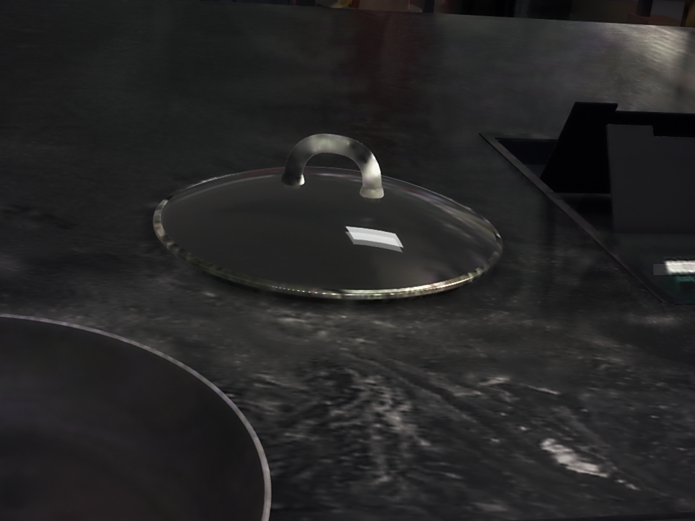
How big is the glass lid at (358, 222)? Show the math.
True size ≈ 23.5 cm
Opposite edges: (162, 200), (500, 238)
Size in pixels = sqrt((500 - 162)^2 + (238 - 200)^2) = 340 px
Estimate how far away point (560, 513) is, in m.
0.452
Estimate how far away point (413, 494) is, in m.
0.456
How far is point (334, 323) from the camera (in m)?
0.606
